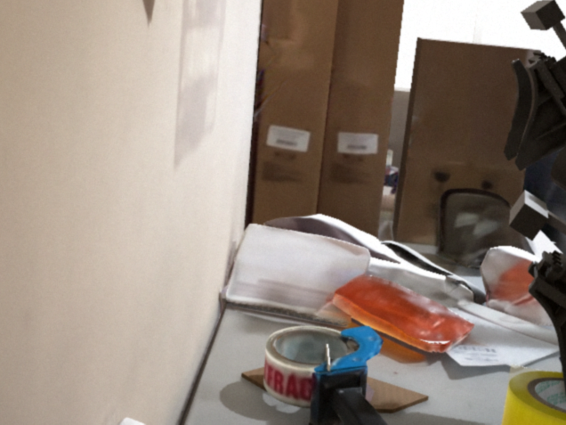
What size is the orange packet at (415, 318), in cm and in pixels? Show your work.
Actual size ≈ 17.2 cm
Edge pixels: (340, 286), (462, 339)
Apparent size = √((462 − 340)² + (339 − 286)²) = 133 px
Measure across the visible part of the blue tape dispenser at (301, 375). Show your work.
Actual size ≈ 10.8 cm
Edge pixels: (264, 375), (367, 375)
Apparent size = 367 − 264 = 103 px
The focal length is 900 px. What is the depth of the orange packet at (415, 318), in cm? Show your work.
Depth = focal length × actual size / apparent size = 900 × 17.2 / 133 = 116.4 cm
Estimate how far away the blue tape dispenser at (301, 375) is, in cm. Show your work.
Depth = focal length × actual size / apparent size = 900 × 10.8 / 103 = 94.4 cm
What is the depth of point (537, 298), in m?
0.816
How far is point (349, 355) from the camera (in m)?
0.899
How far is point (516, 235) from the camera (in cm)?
144.2
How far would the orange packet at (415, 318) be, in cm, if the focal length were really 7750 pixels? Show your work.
Depth = focal length × actual size / apparent size = 7750 × 17.2 / 133 = 1002.3 cm
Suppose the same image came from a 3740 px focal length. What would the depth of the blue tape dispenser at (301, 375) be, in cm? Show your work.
Depth = focal length × actual size / apparent size = 3740 × 10.8 / 103 = 392.2 cm
